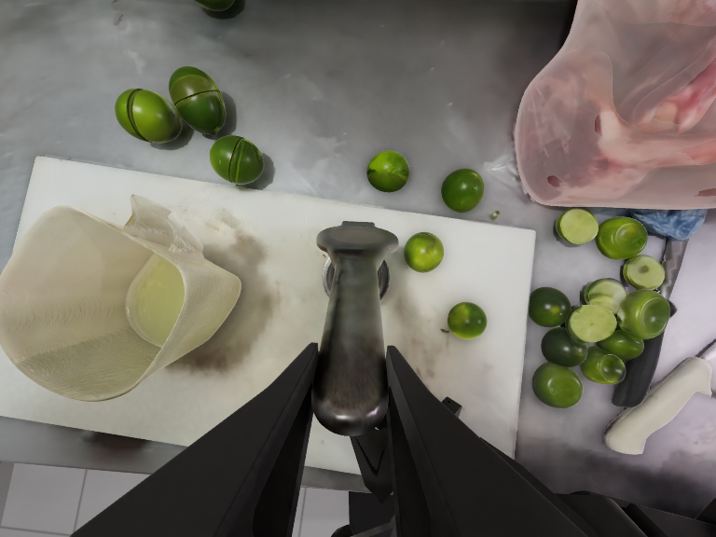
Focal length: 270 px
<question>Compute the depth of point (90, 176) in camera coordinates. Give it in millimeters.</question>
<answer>~312 mm</answer>
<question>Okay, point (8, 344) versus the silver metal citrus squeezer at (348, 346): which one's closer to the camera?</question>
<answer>the silver metal citrus squeezer at (348, 346)</answer>
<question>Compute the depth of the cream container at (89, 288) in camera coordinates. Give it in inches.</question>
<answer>~10 in</answer>
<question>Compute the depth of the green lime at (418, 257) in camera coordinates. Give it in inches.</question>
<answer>~11 in</answer>
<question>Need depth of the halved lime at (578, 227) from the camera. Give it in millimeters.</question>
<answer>~298 mm</answer>
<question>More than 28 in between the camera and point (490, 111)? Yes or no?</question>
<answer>no</answer>
